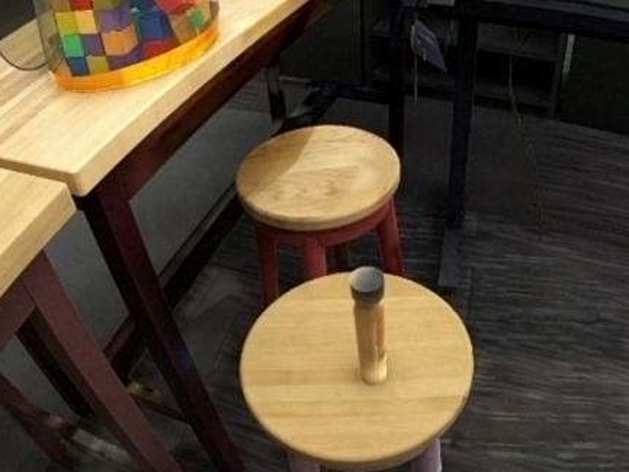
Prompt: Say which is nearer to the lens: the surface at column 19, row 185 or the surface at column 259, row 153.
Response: surface at column 19, row 185

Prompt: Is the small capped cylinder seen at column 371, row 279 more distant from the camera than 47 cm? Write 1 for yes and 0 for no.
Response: 1

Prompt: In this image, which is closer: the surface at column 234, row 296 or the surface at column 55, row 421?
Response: surface at column 55, row 421

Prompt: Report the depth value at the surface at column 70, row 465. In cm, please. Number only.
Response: 139.8

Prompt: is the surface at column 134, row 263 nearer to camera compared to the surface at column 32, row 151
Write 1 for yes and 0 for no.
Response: 0

